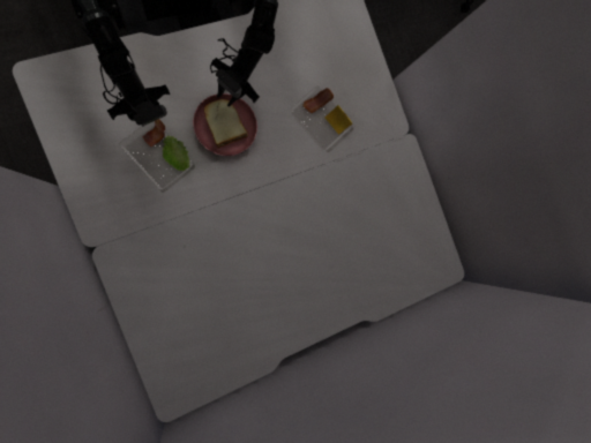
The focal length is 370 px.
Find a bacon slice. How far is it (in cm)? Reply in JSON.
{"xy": [320, 99], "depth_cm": 132.3}
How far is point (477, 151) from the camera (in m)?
1.166
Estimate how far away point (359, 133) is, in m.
1.374
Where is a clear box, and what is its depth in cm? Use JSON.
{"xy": [169, 175], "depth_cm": 121.3}
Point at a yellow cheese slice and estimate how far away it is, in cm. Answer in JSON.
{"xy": [343, 122], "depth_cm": 132.5}
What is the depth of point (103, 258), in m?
1.164
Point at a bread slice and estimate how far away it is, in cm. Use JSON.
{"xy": [217, 122], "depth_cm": 121.6}
